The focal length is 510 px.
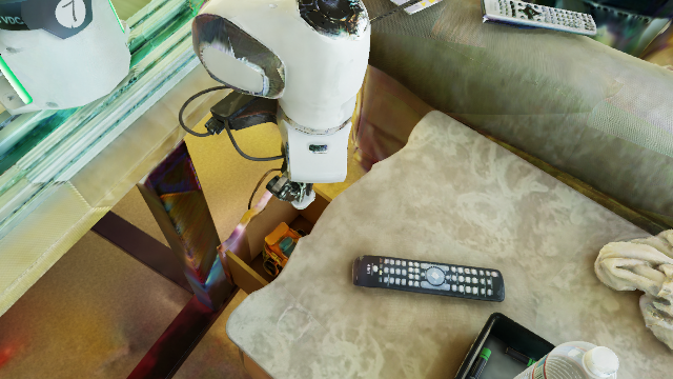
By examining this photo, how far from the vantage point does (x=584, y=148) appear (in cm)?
78.2

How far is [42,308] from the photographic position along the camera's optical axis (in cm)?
126.3

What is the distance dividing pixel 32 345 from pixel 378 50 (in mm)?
1062

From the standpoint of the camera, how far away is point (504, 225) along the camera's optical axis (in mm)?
784

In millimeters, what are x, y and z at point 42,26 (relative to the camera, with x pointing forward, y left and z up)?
(520, 302, 167)

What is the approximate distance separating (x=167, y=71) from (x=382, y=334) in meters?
0.455

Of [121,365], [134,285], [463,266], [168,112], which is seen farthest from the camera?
[134,285]

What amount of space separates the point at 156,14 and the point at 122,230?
69.5 cm

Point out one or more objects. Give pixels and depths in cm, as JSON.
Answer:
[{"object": "black remote", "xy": [365, 271], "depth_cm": 70.7}, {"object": "battery", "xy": [482, 361], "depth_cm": 65.3}, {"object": "silver remote", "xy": [523, 12], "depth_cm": 80.4}]

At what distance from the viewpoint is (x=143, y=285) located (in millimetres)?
1307

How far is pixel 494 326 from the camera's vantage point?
66.9cm

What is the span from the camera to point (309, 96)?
500 millimetres

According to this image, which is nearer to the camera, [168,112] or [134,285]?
[168,112]

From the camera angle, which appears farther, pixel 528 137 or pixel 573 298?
pixel 528 137

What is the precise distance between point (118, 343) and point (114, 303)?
0.346ft

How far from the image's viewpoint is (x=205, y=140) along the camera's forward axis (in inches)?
61.88

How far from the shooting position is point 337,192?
1489 mm

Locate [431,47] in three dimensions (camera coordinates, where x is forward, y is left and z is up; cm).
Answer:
(85.6, -16.1, 23.9)
